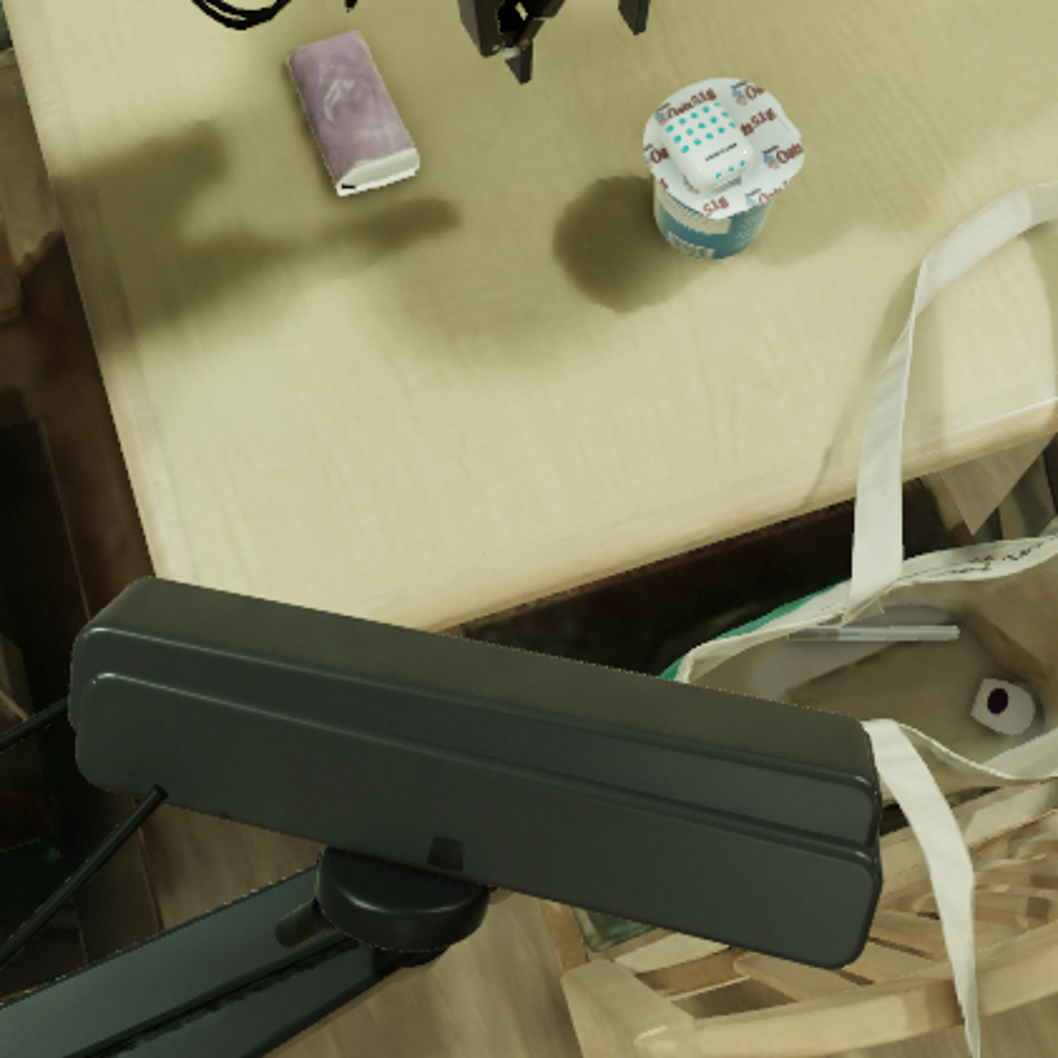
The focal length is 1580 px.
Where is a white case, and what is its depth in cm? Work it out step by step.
Pixel: (707, 149)
Edge pixels: (683, 112), (731, 178)
Apparent size = sqrt((731 - 683)^2 + (178 - 112)^2) = 82 px
Physical size ≈ 5.1 cm
Distance from the camera = focal length * physical size / apparent size = 1580 * 5.1 / 82 = 98.3 cm
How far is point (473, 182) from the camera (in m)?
1.063
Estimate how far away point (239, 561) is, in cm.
96.4
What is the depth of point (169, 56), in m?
1.097
